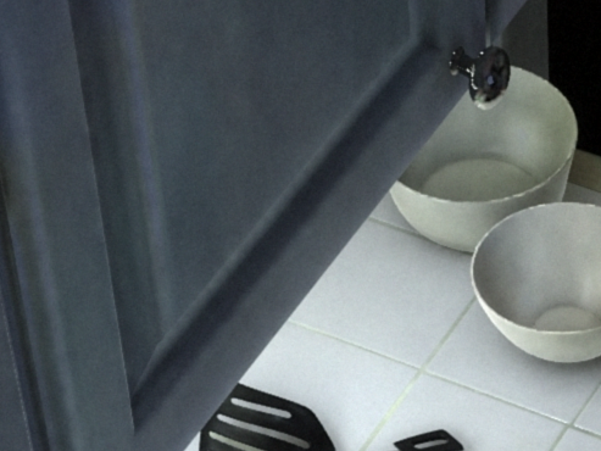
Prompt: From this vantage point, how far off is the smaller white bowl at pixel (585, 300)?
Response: 6.9 ft

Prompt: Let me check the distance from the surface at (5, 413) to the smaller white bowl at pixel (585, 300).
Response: 3.0 ft

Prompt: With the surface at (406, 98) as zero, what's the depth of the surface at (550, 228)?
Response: 2.0 ft

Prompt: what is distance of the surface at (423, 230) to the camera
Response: 7.0 ft

